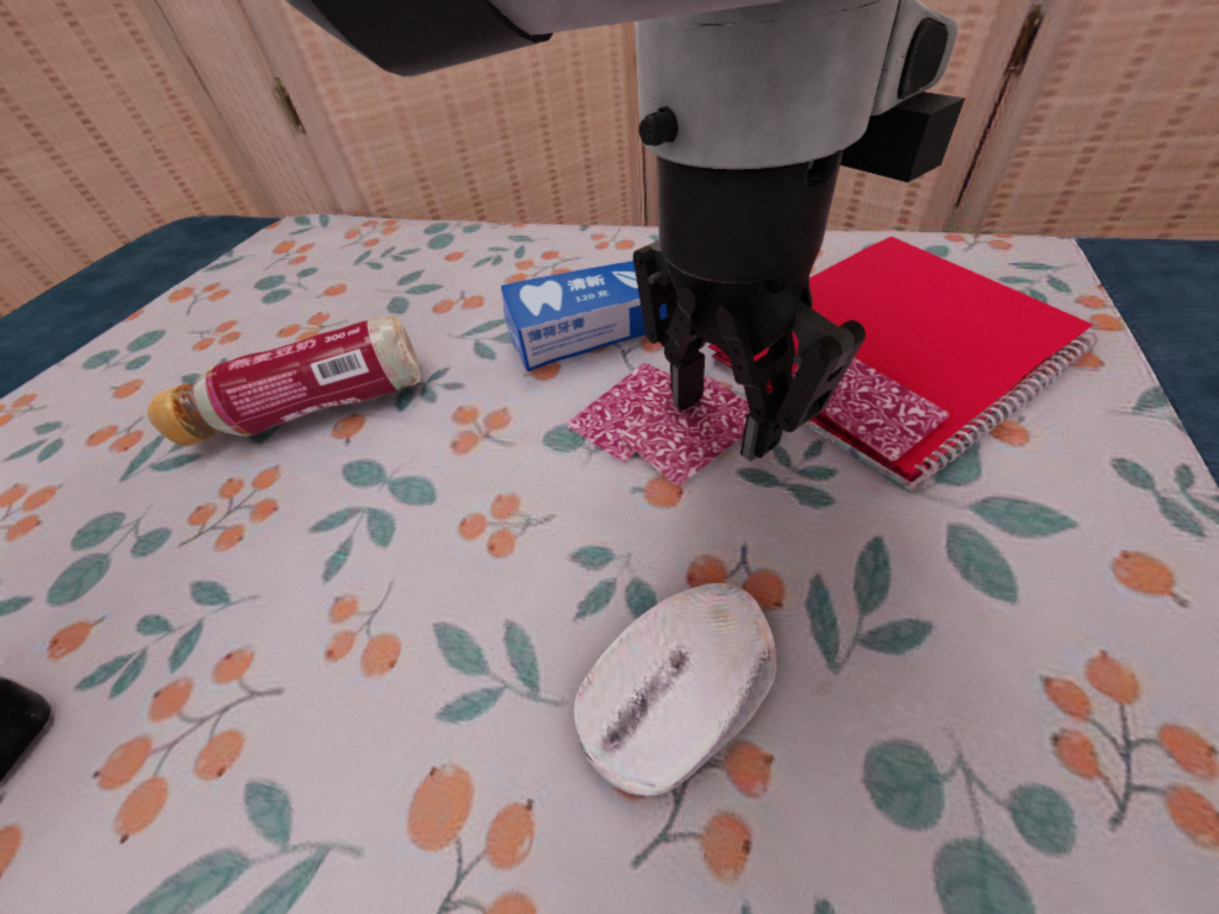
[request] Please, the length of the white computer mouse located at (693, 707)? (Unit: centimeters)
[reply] 10.0cm.
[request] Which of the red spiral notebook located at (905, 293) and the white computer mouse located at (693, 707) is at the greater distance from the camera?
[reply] The red spiral notebook.
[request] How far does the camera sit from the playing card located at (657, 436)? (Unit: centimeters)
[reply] 33.4cm.
